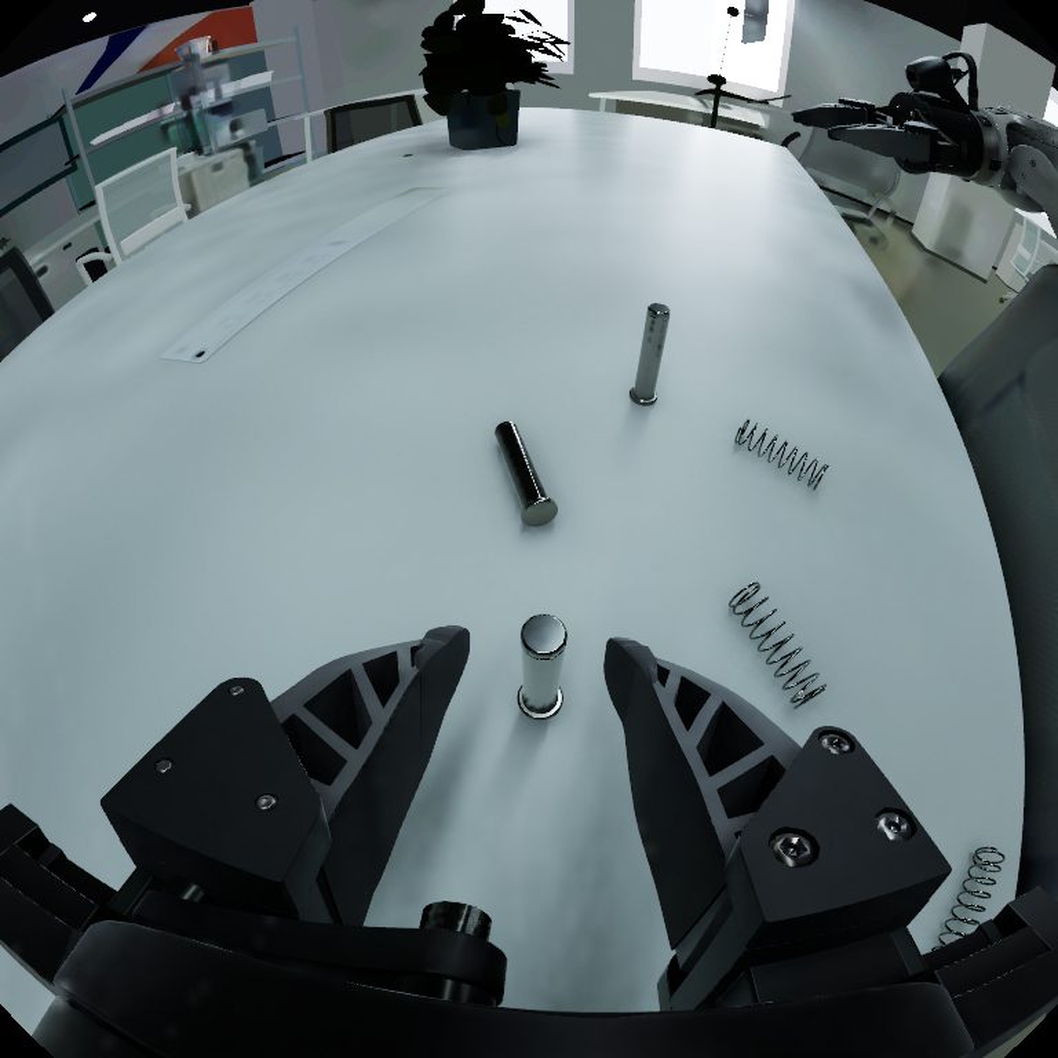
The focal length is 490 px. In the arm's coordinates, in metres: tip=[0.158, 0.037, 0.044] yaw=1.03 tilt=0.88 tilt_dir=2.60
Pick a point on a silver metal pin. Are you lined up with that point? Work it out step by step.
Silver metal pin: pixel (544, 697)
Going straight down, the gripper lands at: (535, 714)
Error right in the image ≈ 0.002 m
Error up in the image ≈ 0.000 m
Image right, in the arm's axes = (cos(yaw), sin(yaw)) = (cos(1.03), sin(1.03)) = (0.515, 0.857)
Image up, in the arm's axes = (-sin(yaw), cos(yaw)) = (-0.857, 0.515)
Move = error right × image right + error up × image up = 0.002 × (0.515, 0.857) + 0.000 × (-0.857, 0.515) = (0.001, 0.002) m
Target = tip + move = (0.158, 0.037) + (0.001, 0.002) = (0.159, 0.039) m
Length of the move = √(0.001² + 0.002²) = 0.002 m
Lined up (within 0.02 m)? 0.002 < 0.02, so yes
